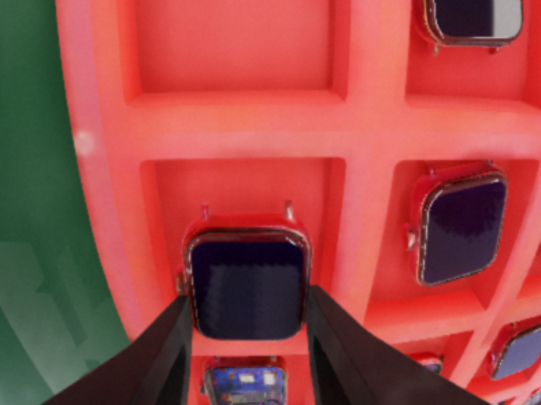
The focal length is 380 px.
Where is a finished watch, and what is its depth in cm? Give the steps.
Location: (225, 289)
Endpoints: (176, 270), (310, 270)
Size in the image = 310 - 176 = 134 px
Actual size ~ 3.8 cm
Depth = focal length * actual size / size in the image = 380 * 3.8 / 134 = 10.8 cm
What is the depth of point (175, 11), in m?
0.094
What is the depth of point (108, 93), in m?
0.089
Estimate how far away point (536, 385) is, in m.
0.160
